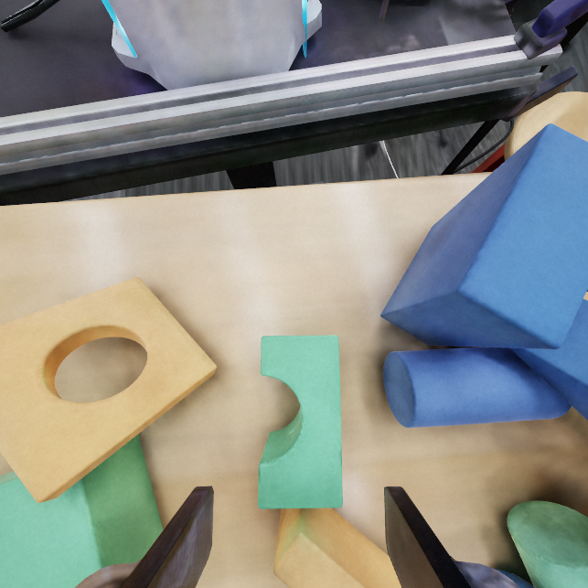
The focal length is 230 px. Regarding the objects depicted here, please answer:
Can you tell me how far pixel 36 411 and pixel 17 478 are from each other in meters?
0.037

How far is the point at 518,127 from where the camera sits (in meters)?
0.533

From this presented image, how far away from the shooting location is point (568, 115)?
0.534 meters

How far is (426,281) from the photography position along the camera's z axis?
4.10 inches

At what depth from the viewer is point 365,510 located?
0.404 ft

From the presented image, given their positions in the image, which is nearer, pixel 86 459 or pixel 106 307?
pixel 86 459

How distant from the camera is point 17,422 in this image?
0.092 meters

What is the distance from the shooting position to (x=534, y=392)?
97 millimetres

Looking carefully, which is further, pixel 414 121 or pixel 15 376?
pixel 414 121

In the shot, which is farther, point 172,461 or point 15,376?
point 172,461

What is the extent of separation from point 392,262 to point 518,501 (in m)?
0.160

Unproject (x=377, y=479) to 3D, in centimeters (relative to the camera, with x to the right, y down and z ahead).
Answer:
(5.0, 11.1, 12.6)

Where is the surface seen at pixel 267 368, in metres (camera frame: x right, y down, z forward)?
(-0.012, 0.036, 0.107)

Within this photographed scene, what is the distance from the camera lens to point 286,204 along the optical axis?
16.7cm

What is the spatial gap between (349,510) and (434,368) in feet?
0.326

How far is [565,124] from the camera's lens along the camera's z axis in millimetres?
529

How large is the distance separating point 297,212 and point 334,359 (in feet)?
0.348

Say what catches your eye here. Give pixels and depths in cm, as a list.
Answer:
- large blue block [507,269]: 7.3 cm
- yellow square block [37,426]: 9.3 cm
- small blue block [453,389]: 9.9 cm
- small green arch block [290,483]: 9.5 cm
